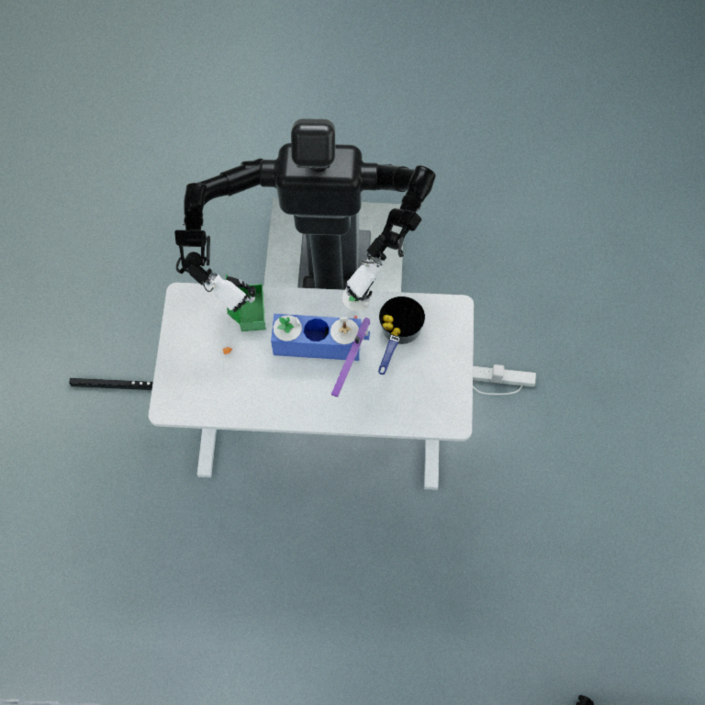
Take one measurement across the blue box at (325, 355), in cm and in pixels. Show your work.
Physical size ≈ 33.0 cm
Edge pixels: (272, 354), (359, 357)
Apparent size = sqrt((359 - 272)^2 + (357 - 354)^2) = 87 px
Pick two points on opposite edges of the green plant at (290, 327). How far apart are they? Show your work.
Physical size ≈ 10.4 cm
Edge pixels: (273, 331), (301, 325)
Apparent size = sqrt((301 - 273)^2 + (331 - 325)^2) = 29 px
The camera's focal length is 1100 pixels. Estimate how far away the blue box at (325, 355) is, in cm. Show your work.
Distance = focal length * physical size / apparent size = 1100 * 33.0 / 87 = 417.2 cm
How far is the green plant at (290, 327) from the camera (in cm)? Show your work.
Distance = focal length * physical size / apparent size = 1100 * 10.4 / 29 = 394.5 cm
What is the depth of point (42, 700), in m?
4.38
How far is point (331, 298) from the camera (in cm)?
429.4
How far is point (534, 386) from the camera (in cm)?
493.6
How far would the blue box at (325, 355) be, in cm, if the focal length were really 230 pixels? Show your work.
Distance = focal length * physical size / apparent size = 230 * 33.0 / 87 = 87.2 cm
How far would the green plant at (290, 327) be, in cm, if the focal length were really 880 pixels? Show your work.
Distance = focal length * physical size / apparent size = 880 * 10.4 / 29 = 315.6 cm
